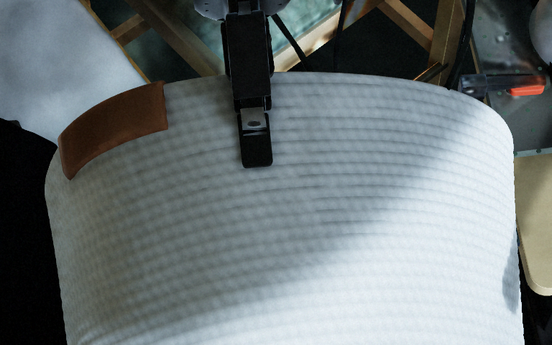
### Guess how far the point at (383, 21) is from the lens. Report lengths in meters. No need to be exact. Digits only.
2.3

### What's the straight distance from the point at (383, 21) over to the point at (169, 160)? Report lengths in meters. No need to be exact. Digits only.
1.6

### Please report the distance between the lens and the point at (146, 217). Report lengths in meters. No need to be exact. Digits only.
0.8

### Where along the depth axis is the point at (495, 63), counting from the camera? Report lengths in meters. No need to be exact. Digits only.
1.3

